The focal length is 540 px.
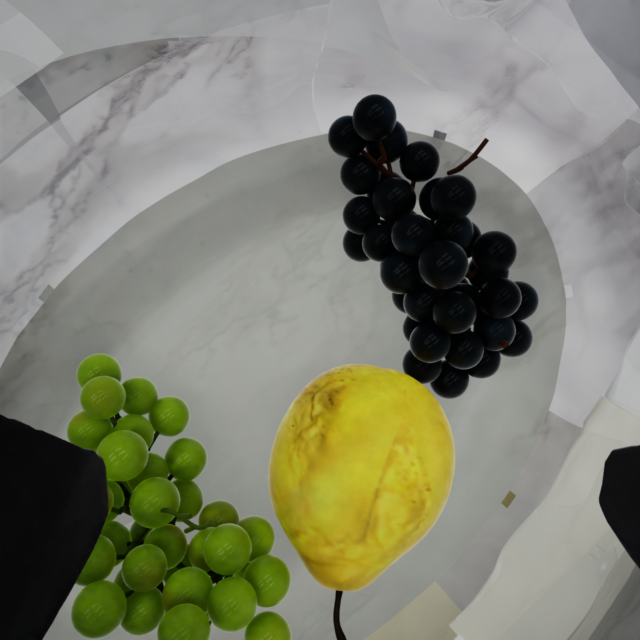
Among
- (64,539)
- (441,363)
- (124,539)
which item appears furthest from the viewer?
(441,363)

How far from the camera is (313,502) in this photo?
0.641ft

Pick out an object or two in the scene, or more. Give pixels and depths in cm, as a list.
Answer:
- green fake grapes (230,549): 19.9 cm
- dark fake grapes (408,264): 22.5 cm
- yellow fake fruit (375,433): 19.6 cm

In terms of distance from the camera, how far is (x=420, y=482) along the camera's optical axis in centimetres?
19.5

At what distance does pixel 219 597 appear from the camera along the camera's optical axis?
192 mm

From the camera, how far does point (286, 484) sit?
20.4 cm

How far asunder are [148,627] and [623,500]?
0.569 ft

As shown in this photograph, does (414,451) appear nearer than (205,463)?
Yes

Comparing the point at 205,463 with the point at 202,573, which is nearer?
the point at 202,573

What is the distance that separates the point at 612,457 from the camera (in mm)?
99

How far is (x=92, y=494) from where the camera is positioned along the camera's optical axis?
0.317 feet

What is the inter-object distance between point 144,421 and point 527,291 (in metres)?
0.174

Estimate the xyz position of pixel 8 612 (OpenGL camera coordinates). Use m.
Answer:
(-0.040, -0.038, -0.071)

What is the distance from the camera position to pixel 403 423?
199 millimetres

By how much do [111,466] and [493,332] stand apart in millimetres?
163

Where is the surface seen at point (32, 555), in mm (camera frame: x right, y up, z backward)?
(-40, -33, -76)

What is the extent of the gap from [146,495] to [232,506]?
43 millimetres

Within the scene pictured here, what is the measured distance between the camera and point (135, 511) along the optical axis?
0.207 m
